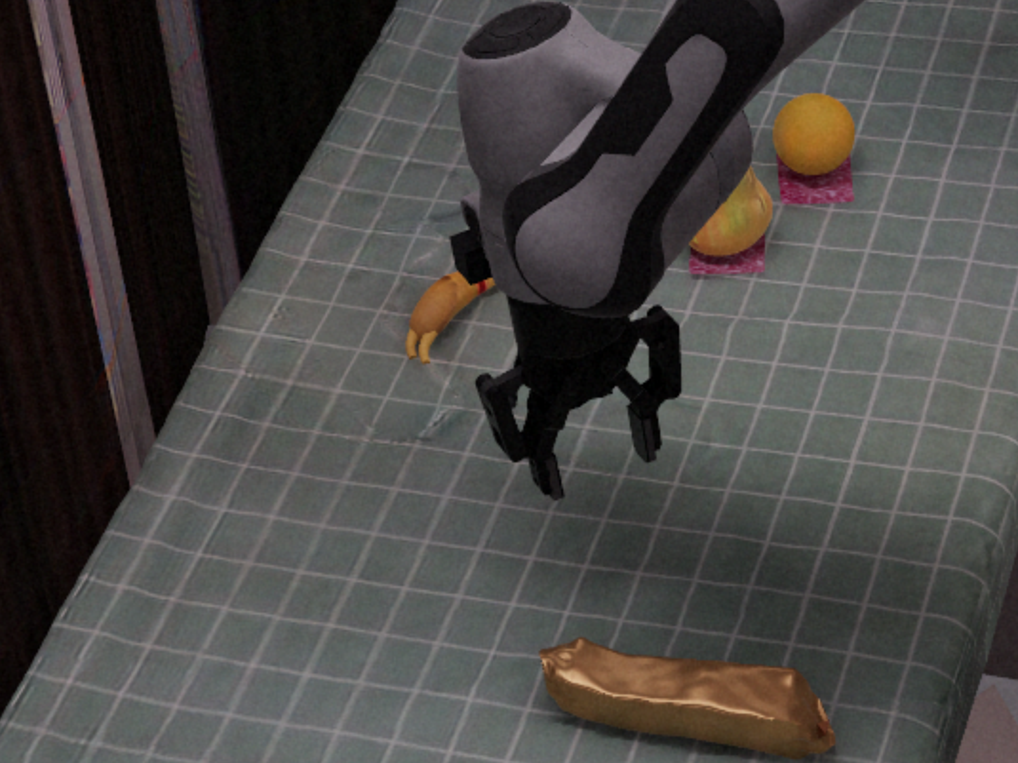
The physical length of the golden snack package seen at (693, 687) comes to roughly eighteen centimetres.
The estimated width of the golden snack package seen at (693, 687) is five centimetres.
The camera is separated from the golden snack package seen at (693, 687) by one hundred ninety-four centimetres.
